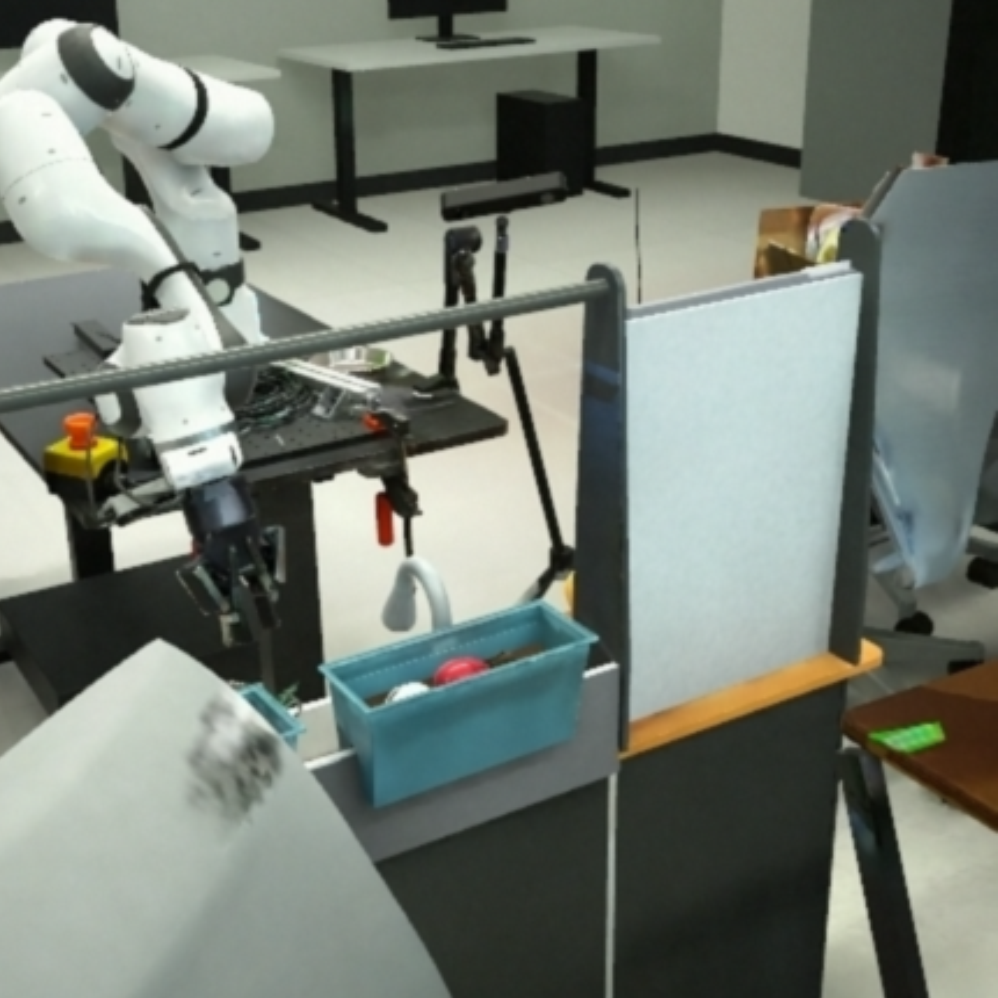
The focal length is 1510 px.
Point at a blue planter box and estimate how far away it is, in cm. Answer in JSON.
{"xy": [409, 729], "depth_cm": 141.0}
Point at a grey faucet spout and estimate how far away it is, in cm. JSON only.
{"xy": [393, 618], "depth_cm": 161.0}
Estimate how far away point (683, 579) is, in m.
1.631
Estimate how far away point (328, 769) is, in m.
1.420
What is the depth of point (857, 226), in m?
1.620
